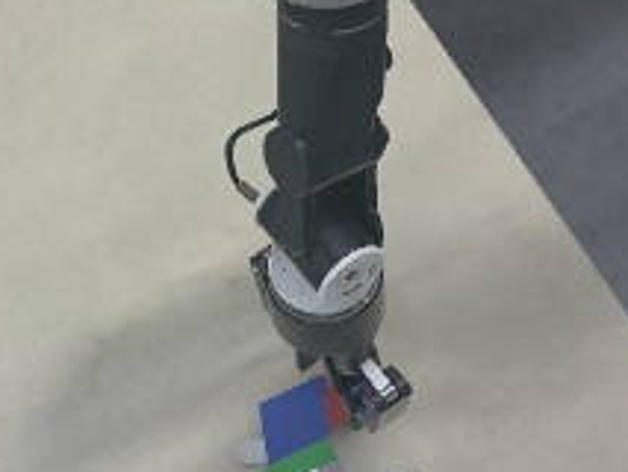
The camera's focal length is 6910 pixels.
Q1. Calculate the distance from the spot at x=490, y=328 to the spot at x=204, y=10. In m, please. Round it. Tell me briefly.
A1. Roughly 0.3 m.

Q2. Camera-to-spot at x=567, y=443 range (m)? Round it. Tell me briefly.
A2. Approximately 4.5 m.

Q3. Give the depth of the spot at x=358, y=28 relative to the camera. In m, please. Round it. Tell me briefly.
A3. About 4.2 m.

